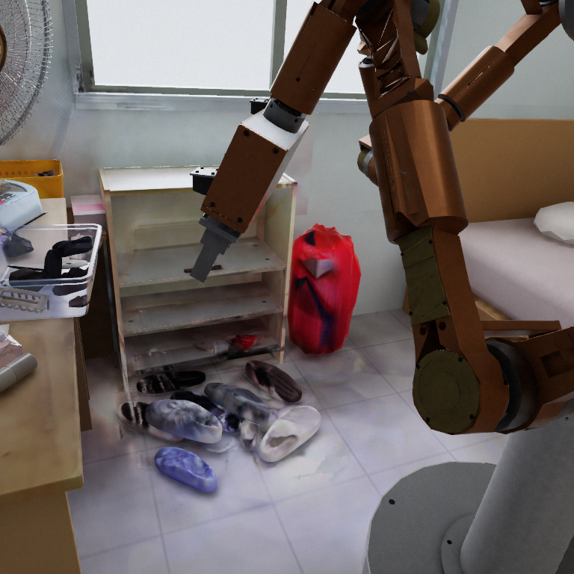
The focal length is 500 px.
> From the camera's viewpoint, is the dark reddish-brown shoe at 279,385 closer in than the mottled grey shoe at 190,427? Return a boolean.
False
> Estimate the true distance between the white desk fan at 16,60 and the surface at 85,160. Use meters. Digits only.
0.50
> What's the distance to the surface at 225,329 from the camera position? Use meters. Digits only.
2.01
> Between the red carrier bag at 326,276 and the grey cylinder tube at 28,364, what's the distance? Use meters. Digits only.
1.20
